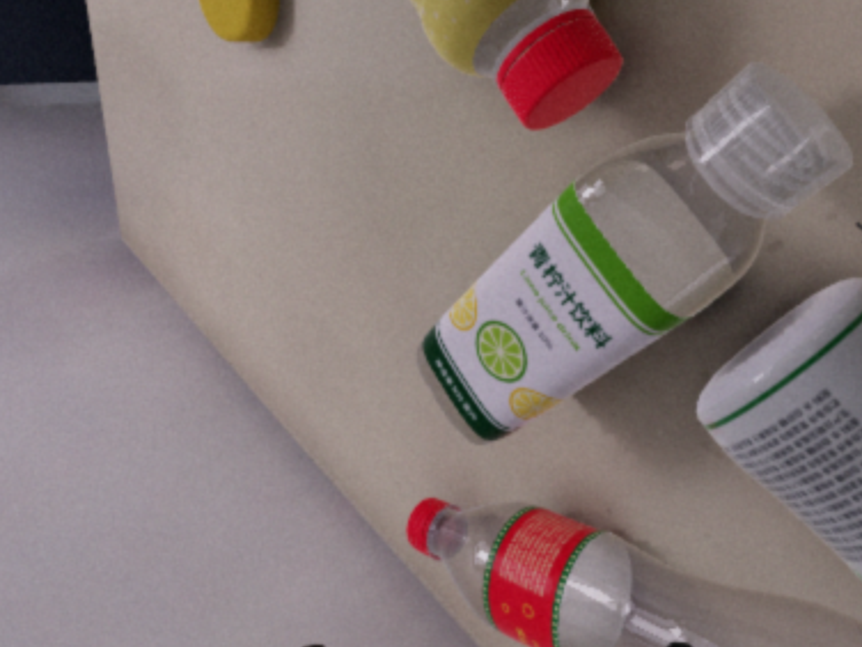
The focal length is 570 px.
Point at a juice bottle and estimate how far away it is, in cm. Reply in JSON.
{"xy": [590, 253], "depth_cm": 17.7}
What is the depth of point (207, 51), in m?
0.433
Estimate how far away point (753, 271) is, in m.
0.203
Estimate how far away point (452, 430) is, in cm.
35.1
